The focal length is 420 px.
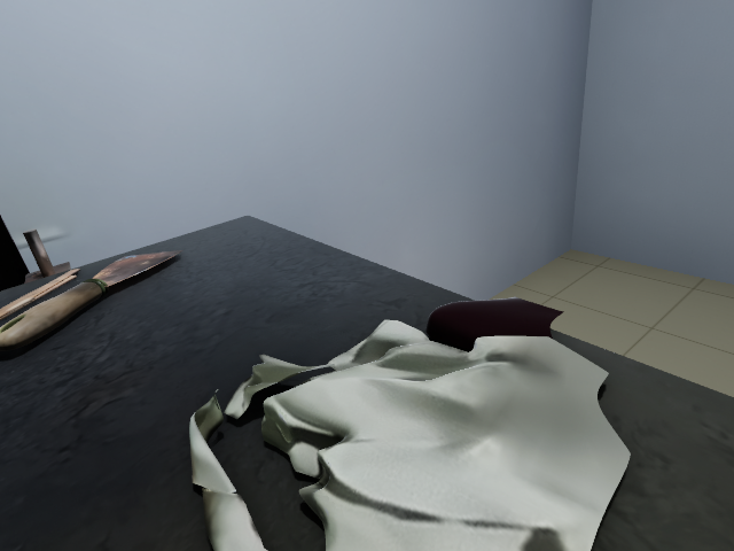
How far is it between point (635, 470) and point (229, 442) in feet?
0.586

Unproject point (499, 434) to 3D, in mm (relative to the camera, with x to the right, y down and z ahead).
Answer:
(54, 65, 172)

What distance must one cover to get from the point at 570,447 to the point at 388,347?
11.3cm

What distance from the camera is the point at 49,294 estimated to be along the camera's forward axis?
16.94 inches

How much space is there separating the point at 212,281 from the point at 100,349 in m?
0.113

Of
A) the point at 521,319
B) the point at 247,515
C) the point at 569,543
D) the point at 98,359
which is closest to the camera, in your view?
the point at 569,543

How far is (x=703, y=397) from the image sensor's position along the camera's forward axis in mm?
192

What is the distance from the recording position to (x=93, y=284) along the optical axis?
39.0 centimetres

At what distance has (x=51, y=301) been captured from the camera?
1.160 ft

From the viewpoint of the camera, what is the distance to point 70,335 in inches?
13.34

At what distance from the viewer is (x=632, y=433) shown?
0.180m

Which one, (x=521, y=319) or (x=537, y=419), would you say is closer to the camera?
(x=537, y=419)

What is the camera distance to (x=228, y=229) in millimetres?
557

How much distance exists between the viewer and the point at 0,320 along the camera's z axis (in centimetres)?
38.7

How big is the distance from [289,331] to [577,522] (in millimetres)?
204

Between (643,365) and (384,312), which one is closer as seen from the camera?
(643,365)

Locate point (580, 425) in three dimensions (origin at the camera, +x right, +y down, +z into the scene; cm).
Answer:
(8.9, 6.2, 17.5)

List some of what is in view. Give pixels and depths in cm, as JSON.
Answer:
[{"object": "rusty metal scraper", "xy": [46, 313], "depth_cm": 33.9}, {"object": "off-white cloth rag", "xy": [367, 433], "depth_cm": 17.3}, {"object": "pale wooden stick", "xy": [64, 279], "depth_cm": 45.7}, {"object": "dark maroon rag", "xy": [460, 320], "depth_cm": 24.2}]
